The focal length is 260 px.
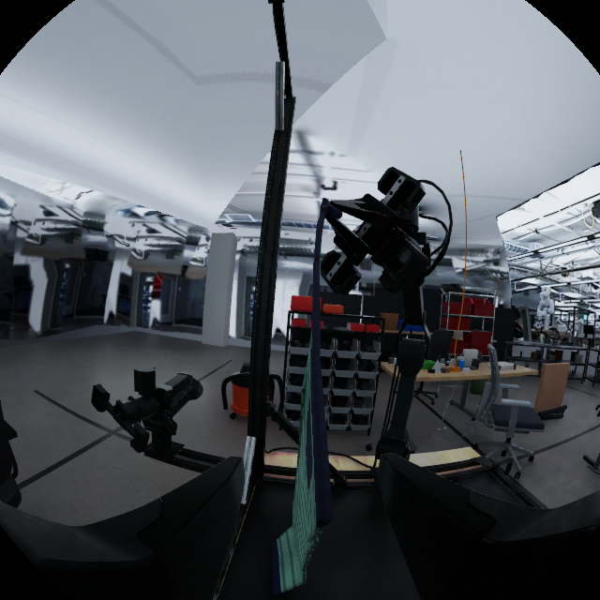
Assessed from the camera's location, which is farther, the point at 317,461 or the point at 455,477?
the point at 455,477

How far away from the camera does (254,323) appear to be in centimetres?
56.4

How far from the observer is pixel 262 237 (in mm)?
568

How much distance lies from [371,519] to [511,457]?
0.514 m

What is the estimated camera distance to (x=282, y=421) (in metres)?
0.556

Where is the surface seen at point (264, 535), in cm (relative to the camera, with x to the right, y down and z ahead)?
(-7.2, 48.0, 36.8)

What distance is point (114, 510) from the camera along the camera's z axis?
0.874 meters

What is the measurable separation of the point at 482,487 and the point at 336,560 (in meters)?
0.477

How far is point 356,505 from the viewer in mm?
478

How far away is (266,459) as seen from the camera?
684mm

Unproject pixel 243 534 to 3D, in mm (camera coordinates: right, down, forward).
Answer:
(-115, 476, 362)

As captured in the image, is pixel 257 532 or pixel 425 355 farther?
pixel 425 355

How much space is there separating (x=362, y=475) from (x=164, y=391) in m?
0.588

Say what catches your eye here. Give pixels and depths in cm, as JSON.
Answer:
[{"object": "striped cloth", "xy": [286, 553], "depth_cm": 28.4}]

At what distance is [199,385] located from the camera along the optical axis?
827mm

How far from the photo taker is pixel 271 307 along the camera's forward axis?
1.848 feet

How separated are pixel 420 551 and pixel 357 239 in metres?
0.307
